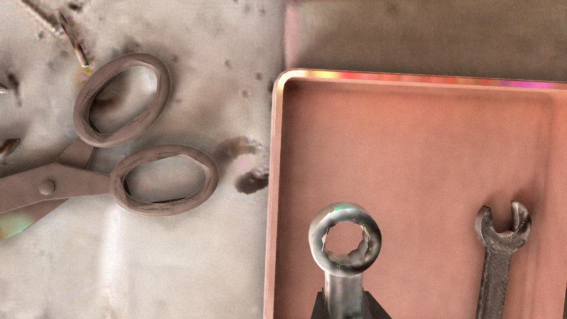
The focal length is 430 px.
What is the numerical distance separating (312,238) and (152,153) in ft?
0.268

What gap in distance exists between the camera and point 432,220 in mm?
175

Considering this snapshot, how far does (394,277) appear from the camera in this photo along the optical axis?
17.6cm

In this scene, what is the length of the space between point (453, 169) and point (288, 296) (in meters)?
0.085

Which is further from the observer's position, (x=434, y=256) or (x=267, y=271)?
(x=434, y=256)

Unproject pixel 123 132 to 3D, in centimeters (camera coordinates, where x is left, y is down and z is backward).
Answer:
(6.0, -1.0, -16.0)

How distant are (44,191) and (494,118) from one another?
17.7 centimetres

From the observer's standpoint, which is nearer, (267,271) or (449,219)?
(267,271)

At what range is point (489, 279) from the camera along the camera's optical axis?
6.83 inches

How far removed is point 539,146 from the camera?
0.574 feet

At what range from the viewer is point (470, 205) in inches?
6.91

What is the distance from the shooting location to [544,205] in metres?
0.174

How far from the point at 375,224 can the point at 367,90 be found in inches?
2.97

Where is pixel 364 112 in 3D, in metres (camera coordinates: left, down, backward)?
(-0.032, -0.019, -0.169)

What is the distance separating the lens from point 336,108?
16.8cm

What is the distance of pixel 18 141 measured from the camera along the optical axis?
0.528 feet
